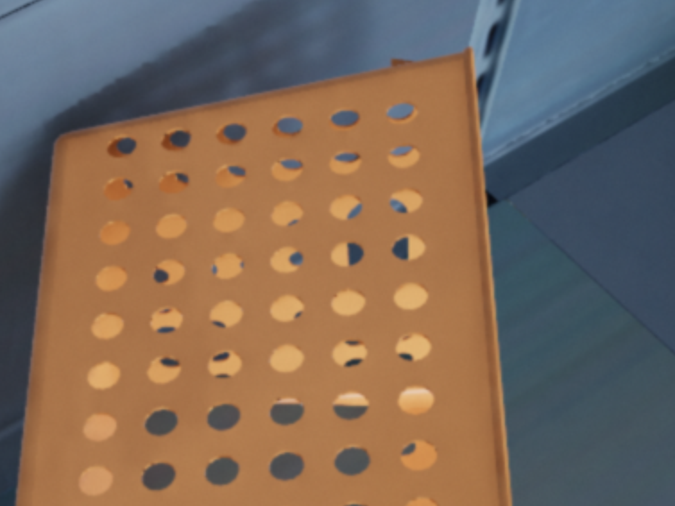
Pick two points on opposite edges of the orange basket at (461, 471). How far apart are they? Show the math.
True span: about 11.5 cm
Opposite edges: (23, 433), (506, 433)
Apparent span = 506 - 23 = 483 px
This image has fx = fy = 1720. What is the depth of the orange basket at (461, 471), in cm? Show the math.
Distance from the camera = focal length * true span / apparent span = 1720 * 11.5 / 483 = 41.0 cm
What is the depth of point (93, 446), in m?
0.412
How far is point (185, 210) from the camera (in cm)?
44.8
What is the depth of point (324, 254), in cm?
42.9
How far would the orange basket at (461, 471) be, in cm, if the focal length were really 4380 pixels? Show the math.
Distance from the camera = focal length * true span / apparent span = 4380 * 11.5 / 483 = 104.3 cm
